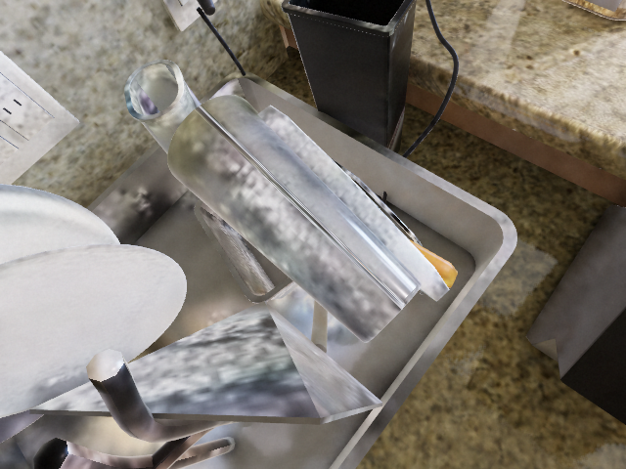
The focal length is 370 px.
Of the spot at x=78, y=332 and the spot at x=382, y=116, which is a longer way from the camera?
spot at x=382, y=116
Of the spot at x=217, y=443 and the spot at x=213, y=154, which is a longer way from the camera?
spot at x=217, y=443
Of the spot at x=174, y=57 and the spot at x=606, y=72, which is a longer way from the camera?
spot at x=174, y=57
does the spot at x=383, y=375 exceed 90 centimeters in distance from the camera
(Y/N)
N
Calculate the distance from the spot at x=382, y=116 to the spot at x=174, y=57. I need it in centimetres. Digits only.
27.0
